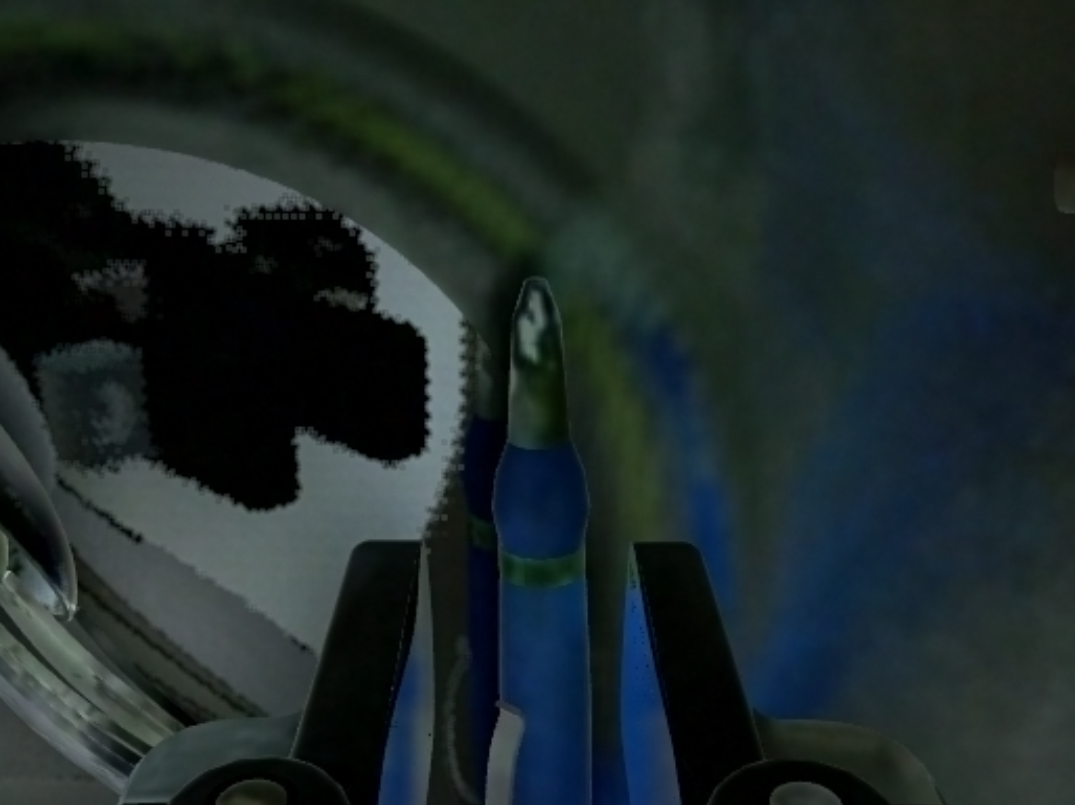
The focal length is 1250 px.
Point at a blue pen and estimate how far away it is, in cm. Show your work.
Position in the image: (536, 496)
Edge pixels: (499, 590), (585, 590)
Apparent span = 585 - 499 = 86 px
Real span ≈ 1.1 cm
Distance from the camera = focal length * real span / apparent span = 1250 * 1.1 / 86 = 16.0 cm
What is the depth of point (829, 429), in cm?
12.7
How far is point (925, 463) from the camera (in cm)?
11.4
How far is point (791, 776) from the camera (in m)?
0.079
